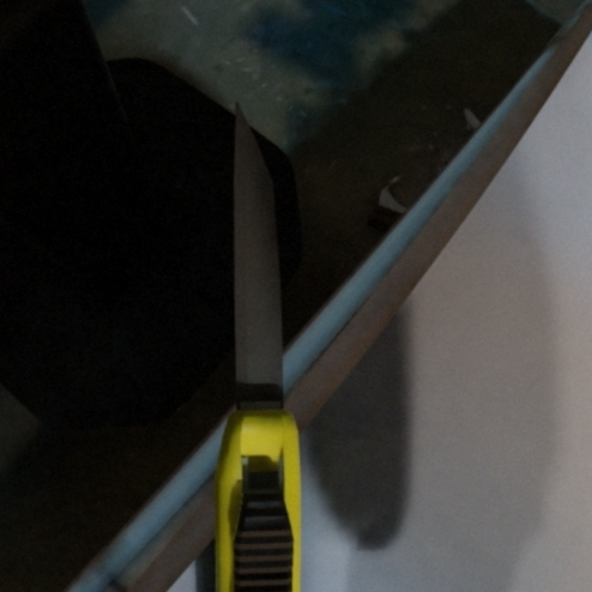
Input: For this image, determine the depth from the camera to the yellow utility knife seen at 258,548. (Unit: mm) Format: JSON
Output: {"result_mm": 77}
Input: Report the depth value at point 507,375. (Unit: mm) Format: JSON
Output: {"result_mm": 104}
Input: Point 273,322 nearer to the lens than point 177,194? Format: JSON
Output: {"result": true}
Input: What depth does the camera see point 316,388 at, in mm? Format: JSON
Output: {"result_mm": 115}
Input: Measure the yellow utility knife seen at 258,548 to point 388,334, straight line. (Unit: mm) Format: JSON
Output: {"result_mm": 48}
